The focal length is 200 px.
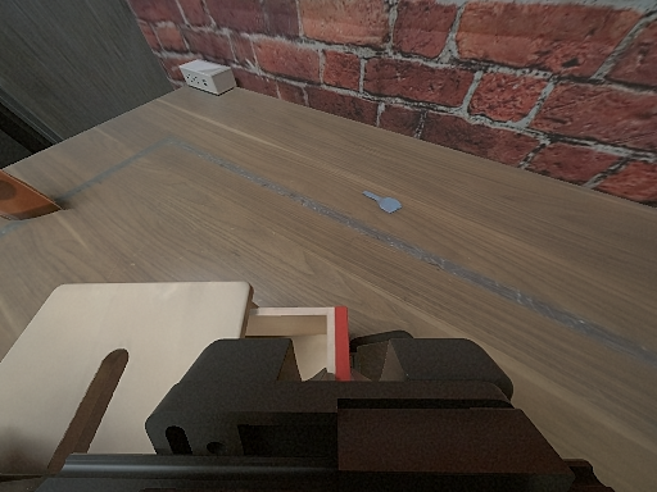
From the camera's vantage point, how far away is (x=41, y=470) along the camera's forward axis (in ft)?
0.326

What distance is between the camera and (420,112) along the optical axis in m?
0.392

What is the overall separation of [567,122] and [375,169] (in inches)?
11.02

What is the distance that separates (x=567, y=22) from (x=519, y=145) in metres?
0.146

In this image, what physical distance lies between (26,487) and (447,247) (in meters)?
0.373

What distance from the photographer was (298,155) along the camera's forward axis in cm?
40.7

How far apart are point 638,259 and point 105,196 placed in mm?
826

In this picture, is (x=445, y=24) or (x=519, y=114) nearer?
(x=445, y=24)

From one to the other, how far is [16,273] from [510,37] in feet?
2.517

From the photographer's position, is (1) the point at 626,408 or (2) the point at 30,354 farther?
(1) the point at 626,408

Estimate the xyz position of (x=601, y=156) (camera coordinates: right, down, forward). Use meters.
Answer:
(0.407, -0.133, 0.299)

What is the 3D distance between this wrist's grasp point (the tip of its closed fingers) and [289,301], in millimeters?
126

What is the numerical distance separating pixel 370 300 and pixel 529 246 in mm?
240

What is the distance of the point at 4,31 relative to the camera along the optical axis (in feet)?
2.963

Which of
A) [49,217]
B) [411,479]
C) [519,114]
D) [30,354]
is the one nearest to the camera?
[411,479]

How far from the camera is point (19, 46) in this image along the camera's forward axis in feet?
3.106

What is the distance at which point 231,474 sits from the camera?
3.0 centimetres

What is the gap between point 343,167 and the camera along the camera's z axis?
1.256ft

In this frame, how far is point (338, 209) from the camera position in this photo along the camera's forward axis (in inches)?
12.91

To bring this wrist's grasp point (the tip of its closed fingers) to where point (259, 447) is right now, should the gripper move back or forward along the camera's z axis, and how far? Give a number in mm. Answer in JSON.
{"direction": "back", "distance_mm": 103}

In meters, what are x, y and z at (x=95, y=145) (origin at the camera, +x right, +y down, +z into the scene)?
(-0.527, -0.228, 0.454)

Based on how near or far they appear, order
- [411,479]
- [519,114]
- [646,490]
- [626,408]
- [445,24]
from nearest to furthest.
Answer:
[411,479] → [646,490] → [626,408] → [445,24] → [519,114]

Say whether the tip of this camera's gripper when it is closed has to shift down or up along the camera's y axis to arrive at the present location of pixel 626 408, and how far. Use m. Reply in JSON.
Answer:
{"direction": "down", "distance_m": 0.063}

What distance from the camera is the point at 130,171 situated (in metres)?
0.400

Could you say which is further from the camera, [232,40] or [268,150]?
[232,40]

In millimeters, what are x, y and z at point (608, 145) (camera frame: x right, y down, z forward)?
(403, -145, 288)

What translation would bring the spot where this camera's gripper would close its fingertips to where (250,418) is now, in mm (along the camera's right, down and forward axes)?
(-18, -62, -109)
